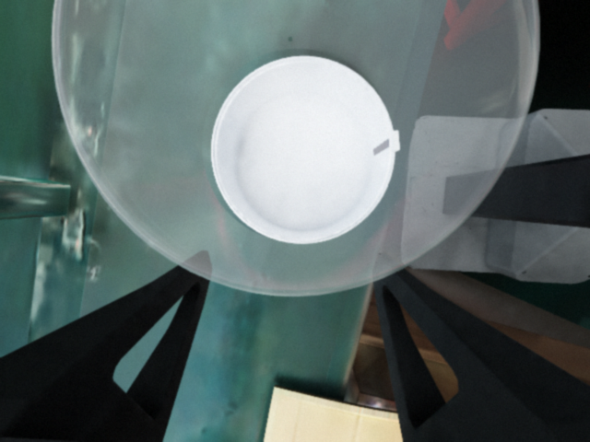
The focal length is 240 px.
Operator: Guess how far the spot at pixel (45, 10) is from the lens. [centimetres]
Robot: around 29.2 centimetres
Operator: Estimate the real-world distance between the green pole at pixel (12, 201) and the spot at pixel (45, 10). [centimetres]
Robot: around 24.5 centimetres
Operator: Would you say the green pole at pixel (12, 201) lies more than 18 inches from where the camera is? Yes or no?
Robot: no
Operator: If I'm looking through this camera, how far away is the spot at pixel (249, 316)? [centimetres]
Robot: around 31.6 centimetres
